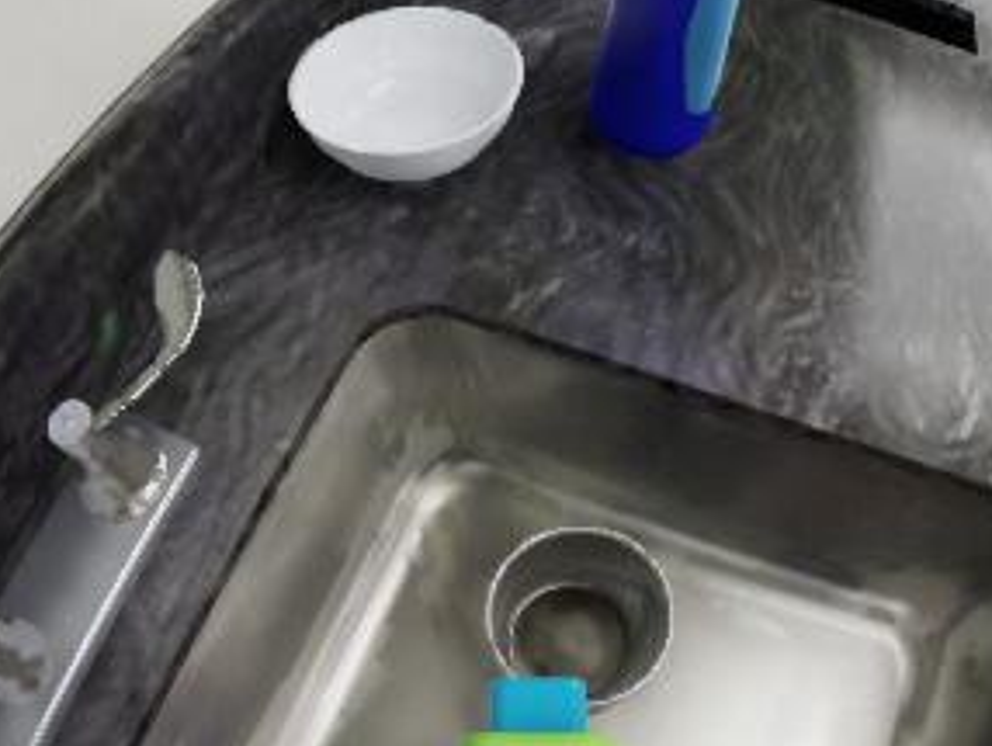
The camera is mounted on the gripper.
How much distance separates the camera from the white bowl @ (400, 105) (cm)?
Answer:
about 46.8 cm
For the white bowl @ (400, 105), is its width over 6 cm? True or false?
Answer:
true
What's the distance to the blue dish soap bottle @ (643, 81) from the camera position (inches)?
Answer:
about 16.1 in
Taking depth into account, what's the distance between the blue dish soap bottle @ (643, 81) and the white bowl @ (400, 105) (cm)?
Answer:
about 15.2 cm
